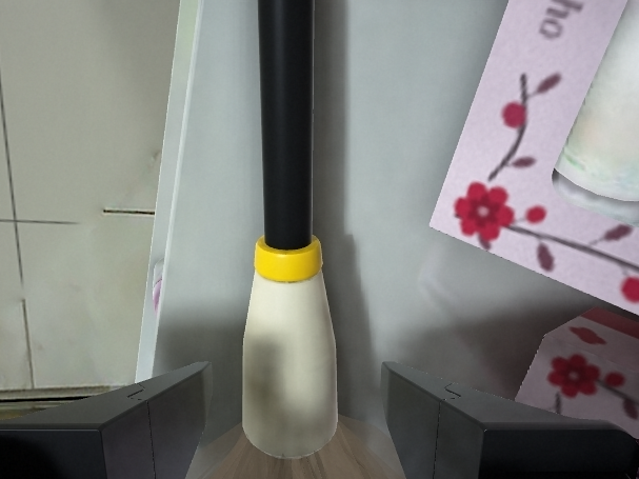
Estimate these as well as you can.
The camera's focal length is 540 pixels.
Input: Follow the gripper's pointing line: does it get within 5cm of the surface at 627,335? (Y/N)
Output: N
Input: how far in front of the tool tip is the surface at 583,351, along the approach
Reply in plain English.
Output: Roughly 1.0cm ahead of the tips.
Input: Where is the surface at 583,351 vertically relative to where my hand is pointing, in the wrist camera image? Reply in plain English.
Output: Shift 0.2cm up to line up.
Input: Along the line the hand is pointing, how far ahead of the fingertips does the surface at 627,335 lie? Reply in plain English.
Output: About 2.8cm, forward only.
